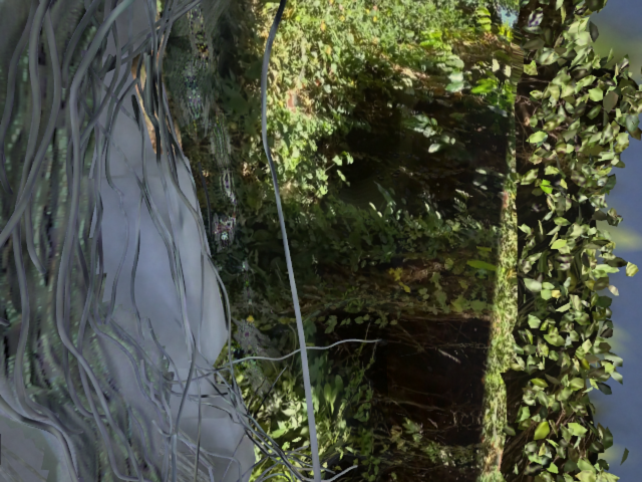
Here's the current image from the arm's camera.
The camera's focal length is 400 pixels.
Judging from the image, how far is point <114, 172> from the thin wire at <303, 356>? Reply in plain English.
My estimate is 20.2 cm.

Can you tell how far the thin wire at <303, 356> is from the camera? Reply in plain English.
That's 19.5 cm.

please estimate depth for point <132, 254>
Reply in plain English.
The depth is 32.4 cm.

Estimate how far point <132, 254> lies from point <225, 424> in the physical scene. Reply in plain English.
I get 23.1 cm.

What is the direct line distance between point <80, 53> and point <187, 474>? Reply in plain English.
About 40.5 cm, straight-line.

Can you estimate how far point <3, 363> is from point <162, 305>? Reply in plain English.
15.0 cm

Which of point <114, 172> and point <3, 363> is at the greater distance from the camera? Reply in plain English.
Probably point <114, 172>.

